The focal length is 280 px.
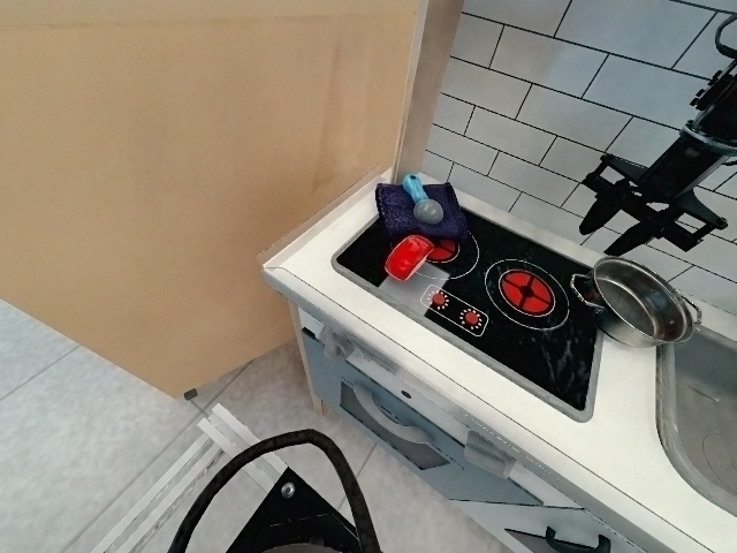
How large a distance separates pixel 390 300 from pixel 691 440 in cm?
35.2

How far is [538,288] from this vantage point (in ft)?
1.038

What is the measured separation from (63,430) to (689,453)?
125.4 centimetres

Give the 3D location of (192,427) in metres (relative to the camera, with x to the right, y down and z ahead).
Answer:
(-0.487, 0.420, 0.790)

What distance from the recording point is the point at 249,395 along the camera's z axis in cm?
85.3

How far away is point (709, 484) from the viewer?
21.5cm

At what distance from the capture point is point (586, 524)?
269 millimetres

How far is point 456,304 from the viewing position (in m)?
0.293

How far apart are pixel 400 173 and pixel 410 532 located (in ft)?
2.740

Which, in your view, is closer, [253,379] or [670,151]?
[670,151]

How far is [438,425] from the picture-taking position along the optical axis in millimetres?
326

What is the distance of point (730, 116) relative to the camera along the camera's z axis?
185 mm

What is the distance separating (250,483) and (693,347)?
90.2 cm

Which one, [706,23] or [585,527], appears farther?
[585,527]

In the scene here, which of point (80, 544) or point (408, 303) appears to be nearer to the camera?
point (408, 303)

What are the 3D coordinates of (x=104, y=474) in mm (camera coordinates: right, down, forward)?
(-662, 494, 713)

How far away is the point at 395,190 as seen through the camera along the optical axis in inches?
14.85
